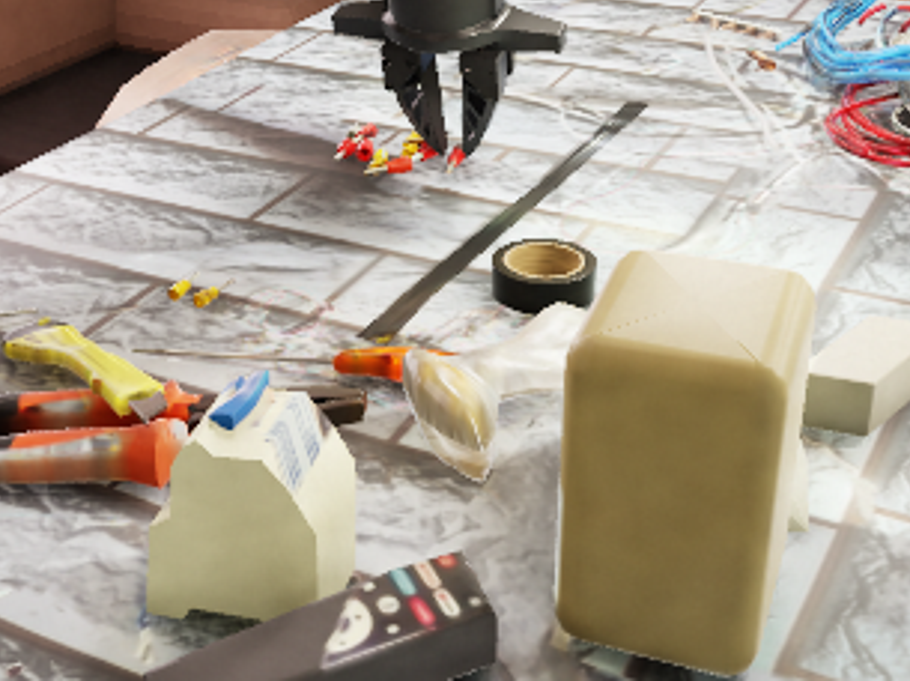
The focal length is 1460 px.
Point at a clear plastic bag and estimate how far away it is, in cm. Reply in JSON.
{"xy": [526, 365], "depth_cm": 69.6}
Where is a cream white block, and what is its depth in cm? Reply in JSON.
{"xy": [264, 479], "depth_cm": 53.6}
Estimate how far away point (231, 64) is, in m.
1.19
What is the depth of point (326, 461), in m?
0.56
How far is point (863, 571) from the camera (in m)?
0.58
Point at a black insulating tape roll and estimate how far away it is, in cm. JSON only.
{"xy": [514, 276], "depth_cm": 78.0}
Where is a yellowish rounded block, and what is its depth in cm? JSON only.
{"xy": [642, 488], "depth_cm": 50.0}
